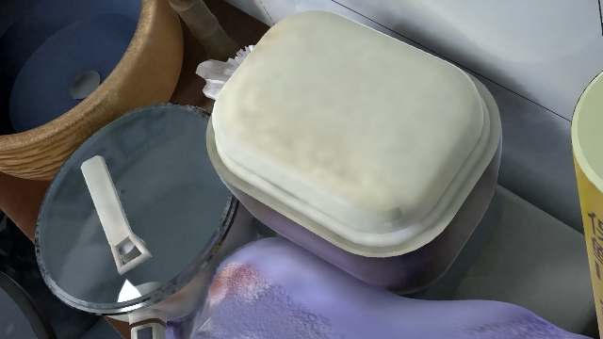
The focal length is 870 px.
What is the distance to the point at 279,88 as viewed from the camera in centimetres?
88.9

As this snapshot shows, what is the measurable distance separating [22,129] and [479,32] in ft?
2.643

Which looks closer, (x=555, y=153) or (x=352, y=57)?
(x=352, y=57)

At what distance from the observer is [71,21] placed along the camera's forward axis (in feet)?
4.777

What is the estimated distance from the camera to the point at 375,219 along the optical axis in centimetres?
81.6

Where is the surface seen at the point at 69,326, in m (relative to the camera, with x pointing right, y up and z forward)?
(-0.542, -0.366, 2.031)

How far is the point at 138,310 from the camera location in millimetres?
1016

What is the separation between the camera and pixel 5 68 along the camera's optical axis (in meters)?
1.431

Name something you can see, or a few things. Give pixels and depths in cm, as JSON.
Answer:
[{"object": "lidded container", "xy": [358, 196], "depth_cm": 81.8}]

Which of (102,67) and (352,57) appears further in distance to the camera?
(102,67)

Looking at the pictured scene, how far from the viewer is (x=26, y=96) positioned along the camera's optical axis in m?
1.420

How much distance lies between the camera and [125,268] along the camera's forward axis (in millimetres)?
976

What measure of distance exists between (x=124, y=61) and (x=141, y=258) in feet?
1.133

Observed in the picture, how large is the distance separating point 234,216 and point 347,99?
0.241 metres

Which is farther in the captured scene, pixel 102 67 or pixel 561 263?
pixel 102 67

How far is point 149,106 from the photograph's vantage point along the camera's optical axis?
116.4 centimetres

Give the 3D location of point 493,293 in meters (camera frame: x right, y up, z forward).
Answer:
(0.229, -0.148, 1.039)

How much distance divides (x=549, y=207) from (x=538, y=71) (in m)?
0.328
